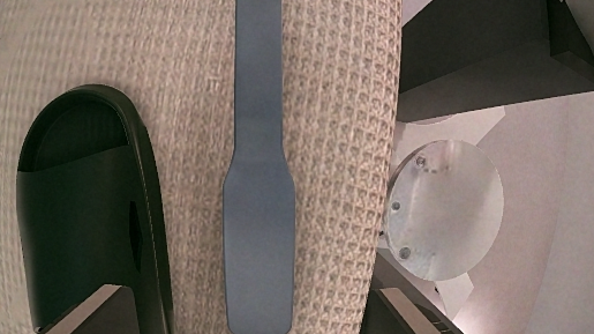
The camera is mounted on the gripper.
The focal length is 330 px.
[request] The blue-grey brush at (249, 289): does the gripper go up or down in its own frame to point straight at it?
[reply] Down.
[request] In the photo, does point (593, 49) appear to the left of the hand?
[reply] No.
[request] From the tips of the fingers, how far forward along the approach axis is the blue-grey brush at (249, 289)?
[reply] About 9 cm.
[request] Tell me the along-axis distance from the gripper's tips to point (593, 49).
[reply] About 10 cm.
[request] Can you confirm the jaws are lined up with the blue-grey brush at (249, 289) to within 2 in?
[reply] Yes.
